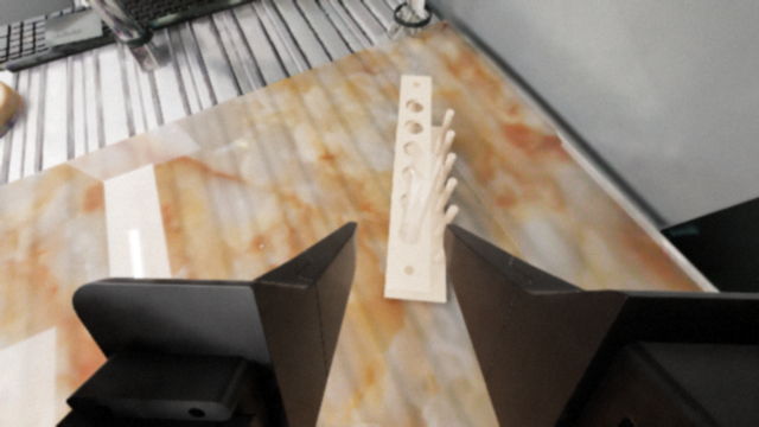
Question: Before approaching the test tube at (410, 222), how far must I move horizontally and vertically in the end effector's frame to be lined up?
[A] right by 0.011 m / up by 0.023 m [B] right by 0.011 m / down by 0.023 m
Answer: B

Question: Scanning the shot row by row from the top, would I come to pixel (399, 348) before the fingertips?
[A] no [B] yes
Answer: A

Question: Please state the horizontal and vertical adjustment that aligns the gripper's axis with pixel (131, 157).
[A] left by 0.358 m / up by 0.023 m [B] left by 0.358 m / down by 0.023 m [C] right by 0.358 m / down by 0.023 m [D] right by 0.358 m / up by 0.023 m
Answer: B

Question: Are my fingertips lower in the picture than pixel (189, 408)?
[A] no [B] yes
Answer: A

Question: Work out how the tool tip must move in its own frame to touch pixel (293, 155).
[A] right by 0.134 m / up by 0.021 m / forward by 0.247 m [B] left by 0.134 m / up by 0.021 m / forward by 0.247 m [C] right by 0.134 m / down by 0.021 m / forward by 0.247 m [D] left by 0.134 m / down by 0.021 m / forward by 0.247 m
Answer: D

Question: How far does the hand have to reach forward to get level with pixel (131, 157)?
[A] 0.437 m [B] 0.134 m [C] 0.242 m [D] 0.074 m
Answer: C

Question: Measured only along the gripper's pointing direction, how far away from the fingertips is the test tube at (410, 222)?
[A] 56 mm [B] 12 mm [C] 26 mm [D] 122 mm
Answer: A

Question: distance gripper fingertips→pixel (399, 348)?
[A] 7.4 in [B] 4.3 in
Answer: A

